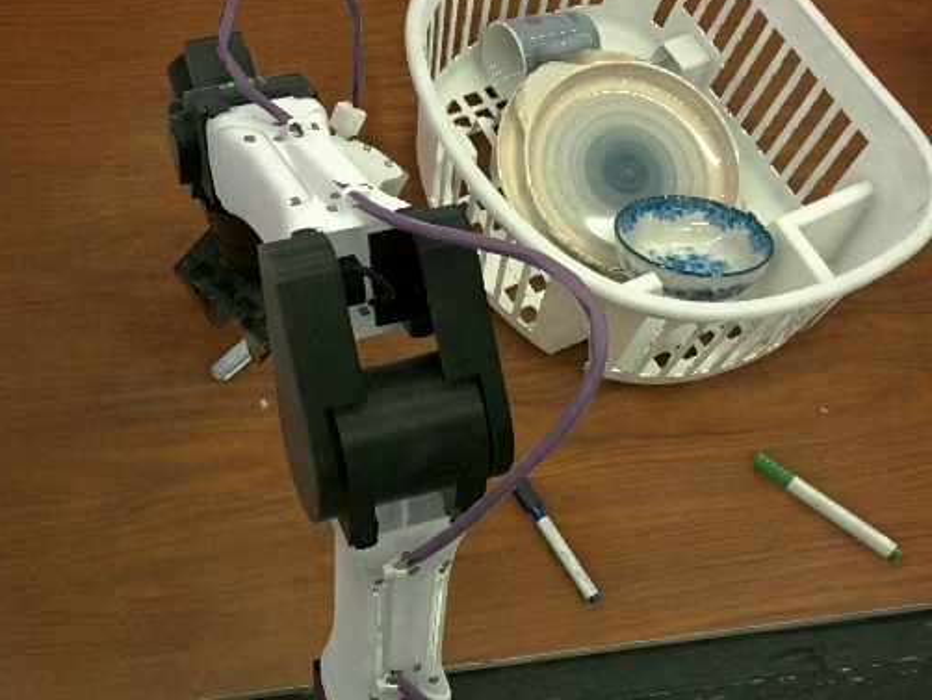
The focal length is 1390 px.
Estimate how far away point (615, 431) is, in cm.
106.6
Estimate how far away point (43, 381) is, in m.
1.05
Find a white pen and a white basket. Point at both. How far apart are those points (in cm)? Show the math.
White pen: pixel (554, 533), depth ≈ 100.9 cm
White basket: pixel (892, 231), depth ≈ 103.8 cm
Offset across the image ≈ 34.0 cm
Depth offset = 103.8 - 100.9 = 2.9 cm
Straight-line distance = √(offset across the image² + depth offset²) = √(34.0² + 2.9²) = 34.1 cm
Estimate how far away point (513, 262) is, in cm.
112.5
